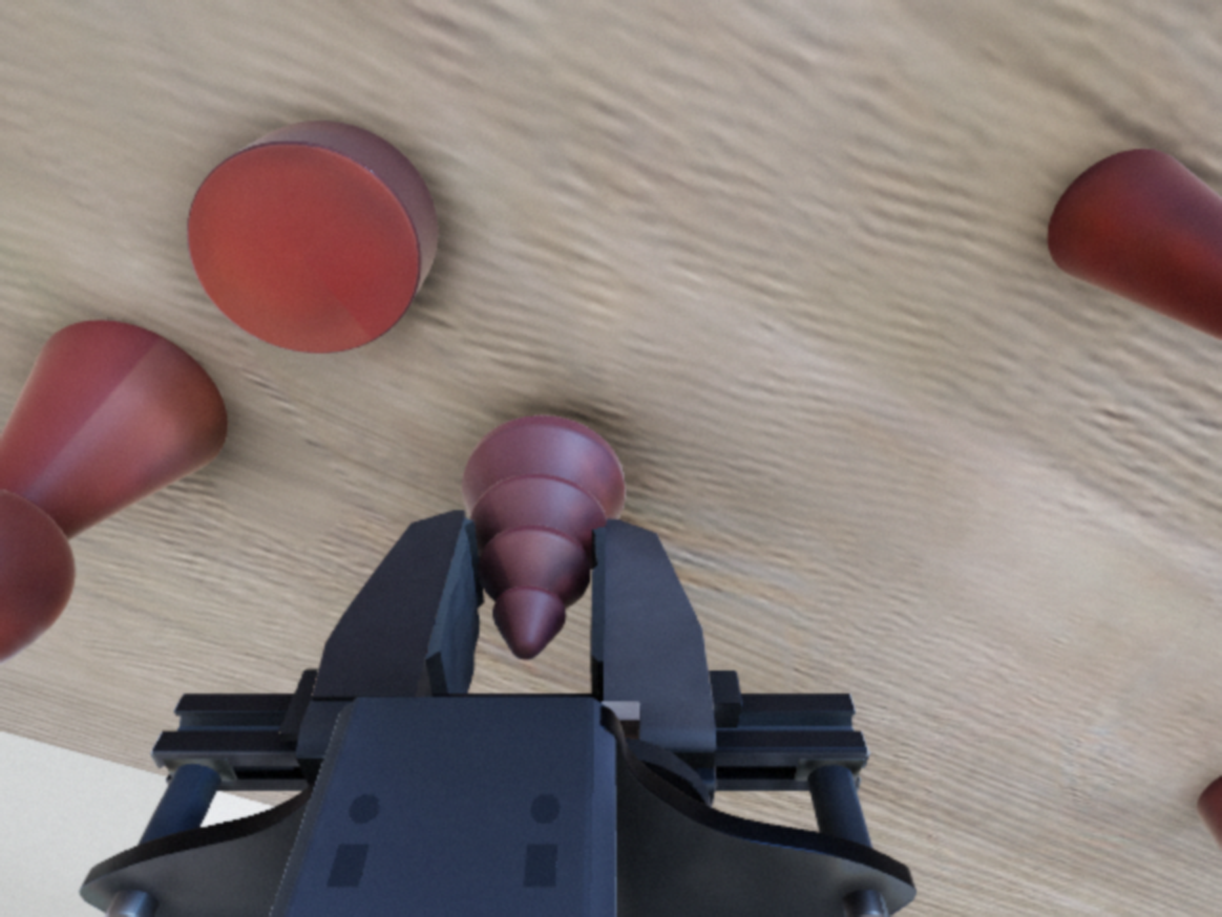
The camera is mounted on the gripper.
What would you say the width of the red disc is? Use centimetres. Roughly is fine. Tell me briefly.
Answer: It's about 4 centimetres across.
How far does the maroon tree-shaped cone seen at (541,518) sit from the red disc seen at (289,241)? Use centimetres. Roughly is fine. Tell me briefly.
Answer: Roughly 7 centimetres.
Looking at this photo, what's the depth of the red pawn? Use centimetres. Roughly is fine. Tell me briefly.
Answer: I'd say 15 centimetres.
